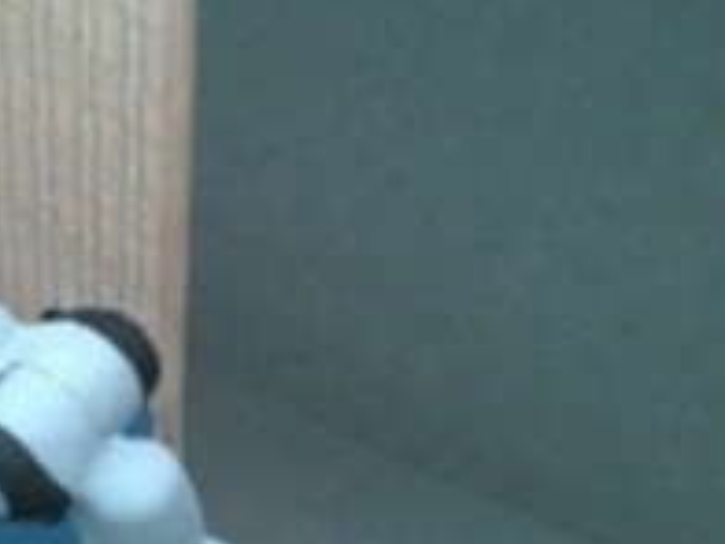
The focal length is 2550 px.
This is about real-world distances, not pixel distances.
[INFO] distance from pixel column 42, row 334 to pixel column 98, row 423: 10 cm.
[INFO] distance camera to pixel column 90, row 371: 221 cm.
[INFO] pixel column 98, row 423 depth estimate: 220 cm.
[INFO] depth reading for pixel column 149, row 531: 221 cm.
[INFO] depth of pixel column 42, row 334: 224 cm.
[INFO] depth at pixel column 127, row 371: 223 cm.
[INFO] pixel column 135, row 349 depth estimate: 224 cm.
